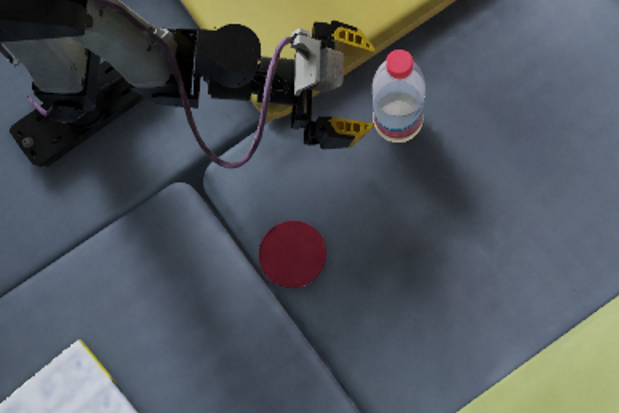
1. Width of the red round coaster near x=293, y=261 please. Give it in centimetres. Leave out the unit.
8.9
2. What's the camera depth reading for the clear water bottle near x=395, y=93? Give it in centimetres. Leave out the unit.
106.3
